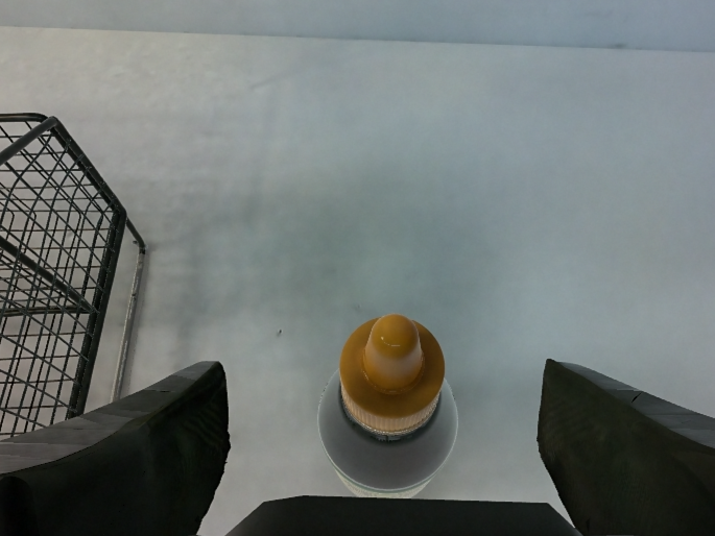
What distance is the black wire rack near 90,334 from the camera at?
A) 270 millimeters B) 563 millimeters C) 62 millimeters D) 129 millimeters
A
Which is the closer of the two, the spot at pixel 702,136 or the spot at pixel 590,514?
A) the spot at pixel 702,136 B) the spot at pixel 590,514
B
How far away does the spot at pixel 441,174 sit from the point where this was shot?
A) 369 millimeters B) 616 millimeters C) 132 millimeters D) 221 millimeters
A
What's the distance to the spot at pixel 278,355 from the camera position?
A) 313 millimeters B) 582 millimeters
A
